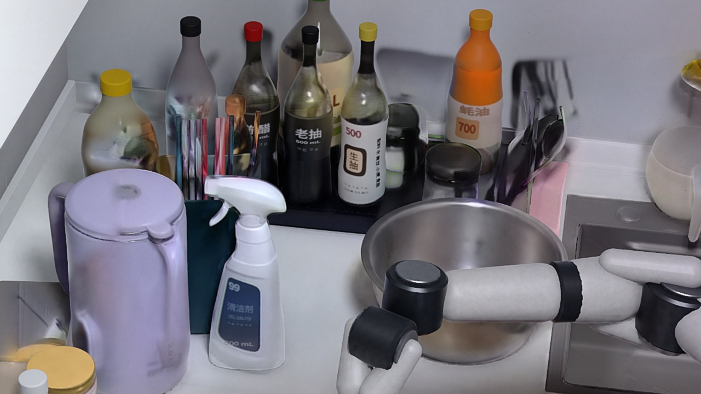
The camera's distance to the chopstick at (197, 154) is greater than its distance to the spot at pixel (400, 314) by 45 centimeters.
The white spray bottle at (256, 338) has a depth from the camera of 233 centimeters.
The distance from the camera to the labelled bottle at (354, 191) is 260 centimeters.
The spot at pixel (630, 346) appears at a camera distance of 275 centimeters.
